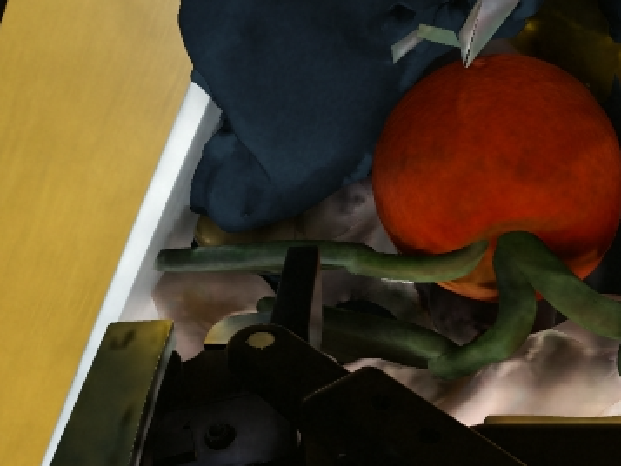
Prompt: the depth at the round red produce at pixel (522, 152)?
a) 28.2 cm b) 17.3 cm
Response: b) 17.3 cm

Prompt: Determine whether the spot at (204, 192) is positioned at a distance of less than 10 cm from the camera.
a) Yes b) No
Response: b) No

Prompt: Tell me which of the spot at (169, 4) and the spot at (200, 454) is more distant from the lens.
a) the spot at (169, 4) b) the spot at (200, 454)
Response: a) the spot at (169, 4)

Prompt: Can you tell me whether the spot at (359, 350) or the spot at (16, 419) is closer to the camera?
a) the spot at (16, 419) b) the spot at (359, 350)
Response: b) the spot at (359, 350)

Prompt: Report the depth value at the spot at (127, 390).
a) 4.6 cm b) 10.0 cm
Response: b) 10.0 cm

